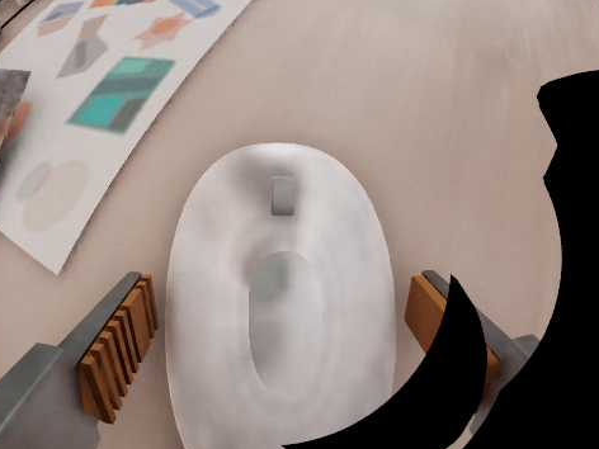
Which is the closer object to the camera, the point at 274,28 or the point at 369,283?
the point at 369,283

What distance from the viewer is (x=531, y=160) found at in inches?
5.85

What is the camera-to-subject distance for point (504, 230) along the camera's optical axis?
0.133 m

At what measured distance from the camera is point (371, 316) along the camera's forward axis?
78 mm

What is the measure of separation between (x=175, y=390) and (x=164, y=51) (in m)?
0.155

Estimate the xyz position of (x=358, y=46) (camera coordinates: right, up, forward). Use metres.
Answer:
(0.033, 0.094, 0.163)

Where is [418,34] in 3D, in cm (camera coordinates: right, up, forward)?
(7.3, 11.1, 17.3)

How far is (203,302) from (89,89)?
13.3cm

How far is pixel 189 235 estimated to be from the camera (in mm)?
85

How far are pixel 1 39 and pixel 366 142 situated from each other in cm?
26.3

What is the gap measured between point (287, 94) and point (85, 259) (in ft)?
0.365

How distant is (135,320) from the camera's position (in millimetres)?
68

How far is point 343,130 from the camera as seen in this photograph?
0.465 feet

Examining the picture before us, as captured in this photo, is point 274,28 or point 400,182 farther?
point 274,28

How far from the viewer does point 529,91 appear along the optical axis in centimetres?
16.8

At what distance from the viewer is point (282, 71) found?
0.151 m

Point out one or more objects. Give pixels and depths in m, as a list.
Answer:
- sticker sheet (72, 160): 0.123 m

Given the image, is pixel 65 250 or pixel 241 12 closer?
pixel 65 250
